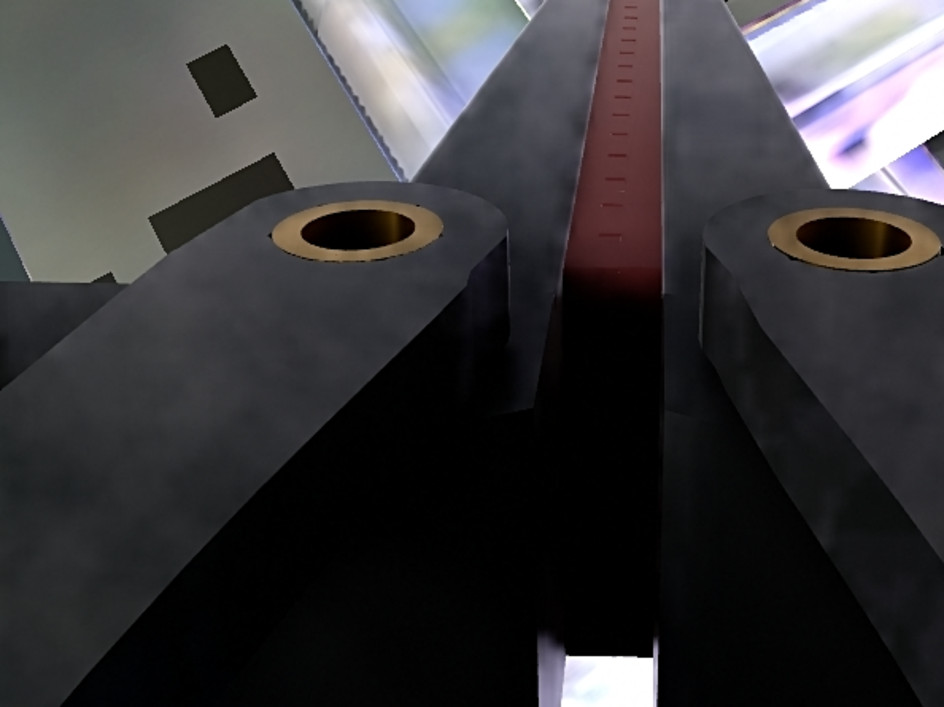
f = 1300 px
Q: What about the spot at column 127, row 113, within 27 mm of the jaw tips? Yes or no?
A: No.
